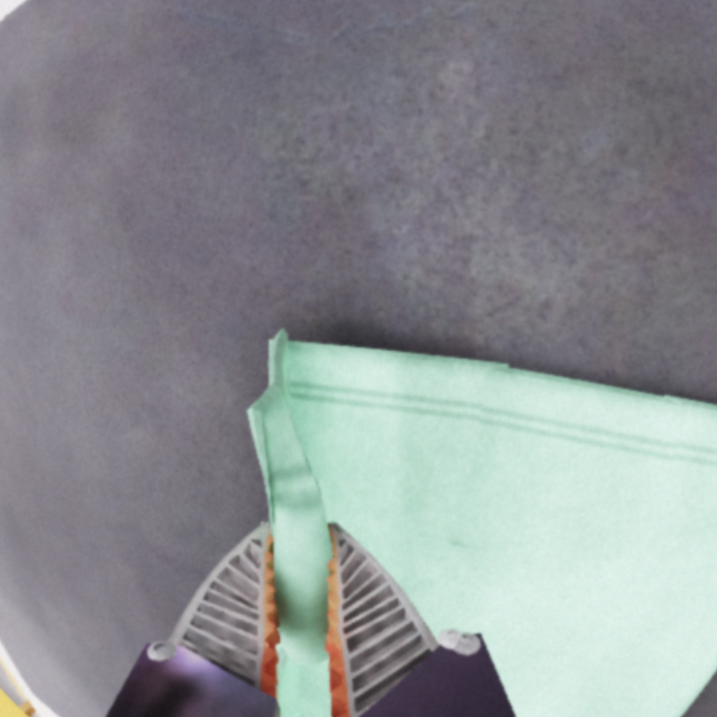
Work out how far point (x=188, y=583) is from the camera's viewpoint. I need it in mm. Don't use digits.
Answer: two hundred forty-seven millimetres
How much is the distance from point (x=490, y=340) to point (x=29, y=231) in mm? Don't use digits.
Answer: two hundred fifty-nine millimetres
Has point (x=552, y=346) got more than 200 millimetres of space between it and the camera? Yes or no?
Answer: no
